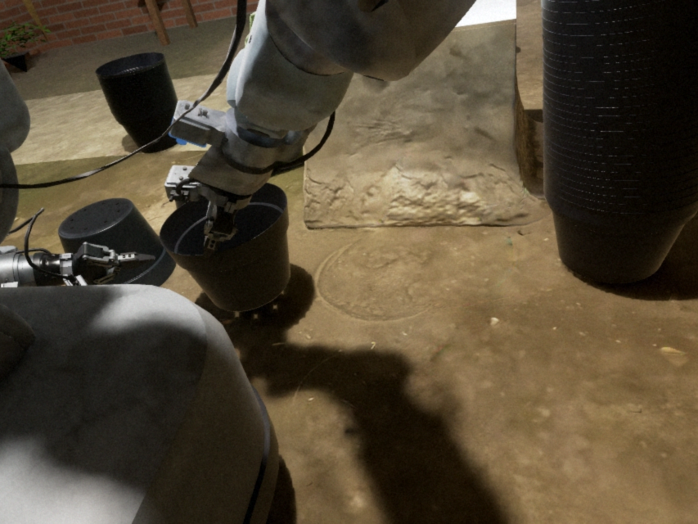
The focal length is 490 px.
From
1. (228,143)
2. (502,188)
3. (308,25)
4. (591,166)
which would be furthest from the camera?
(502,188)

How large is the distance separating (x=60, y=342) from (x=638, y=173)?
2.324 feet

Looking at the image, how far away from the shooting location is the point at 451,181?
971 millimetres

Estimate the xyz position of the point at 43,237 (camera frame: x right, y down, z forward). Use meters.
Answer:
(-0.830, -0.066, 1.292)

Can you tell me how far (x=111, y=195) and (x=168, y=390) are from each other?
1221 millimetres

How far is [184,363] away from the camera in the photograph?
0.43 m

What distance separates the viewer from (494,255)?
0.92m

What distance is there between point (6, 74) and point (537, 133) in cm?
114.4

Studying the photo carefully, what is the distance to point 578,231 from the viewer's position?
0.77 meters

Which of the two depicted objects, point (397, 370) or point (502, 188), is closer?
point (397, 370)

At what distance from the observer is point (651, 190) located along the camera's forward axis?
66.5 centimetres

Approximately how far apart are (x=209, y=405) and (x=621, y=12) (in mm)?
600

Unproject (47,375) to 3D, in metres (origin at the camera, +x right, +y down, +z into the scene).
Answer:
(-0.267, 0.100, 0.420)

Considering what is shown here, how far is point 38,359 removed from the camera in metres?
0.44

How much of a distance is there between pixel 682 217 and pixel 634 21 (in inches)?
11.31

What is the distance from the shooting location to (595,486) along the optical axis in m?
0.56

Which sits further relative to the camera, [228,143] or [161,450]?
[228,143]

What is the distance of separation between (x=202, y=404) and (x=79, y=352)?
5.16 inches

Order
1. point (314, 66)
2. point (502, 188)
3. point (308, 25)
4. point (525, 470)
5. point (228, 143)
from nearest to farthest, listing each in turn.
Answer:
1. point (308, 25)
2. point (314, 66)
3. point (228, 143)
4. point (525, 470)
5. point (502, 188)

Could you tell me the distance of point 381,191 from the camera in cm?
101.5

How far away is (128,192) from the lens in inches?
56.47

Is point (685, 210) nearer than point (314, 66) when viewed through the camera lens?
No

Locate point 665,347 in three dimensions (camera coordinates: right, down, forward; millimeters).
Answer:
(436, 118, 694)
